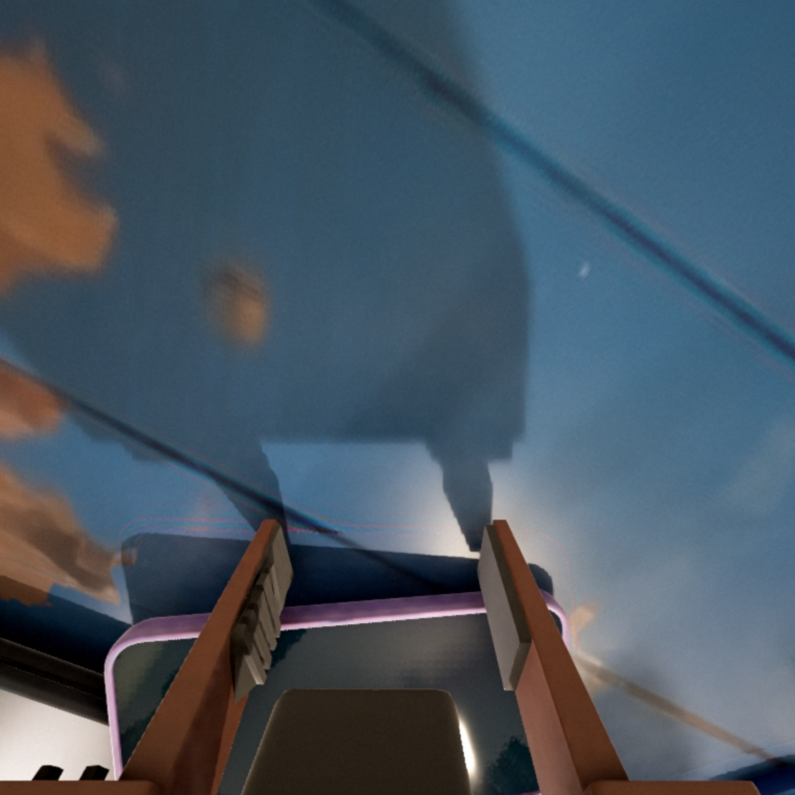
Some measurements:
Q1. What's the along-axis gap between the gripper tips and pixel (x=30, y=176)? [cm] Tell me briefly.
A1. For the fingertips to be even with pixel (x=30, y=176), the arm must advance 3.1 cm.

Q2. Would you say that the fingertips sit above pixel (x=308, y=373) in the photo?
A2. No.

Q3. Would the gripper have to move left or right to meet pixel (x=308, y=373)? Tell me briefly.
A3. Compared with the jaws, pixel (x=308, y=373) is off to the left.

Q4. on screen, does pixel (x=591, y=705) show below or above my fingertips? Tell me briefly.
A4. In the image, pixel (x=591, y=705) is below the fingertips.

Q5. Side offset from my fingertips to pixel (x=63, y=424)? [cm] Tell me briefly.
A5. To line the gripper up with pixel (x=63, y=424), it needs to move 10.9 cm left.

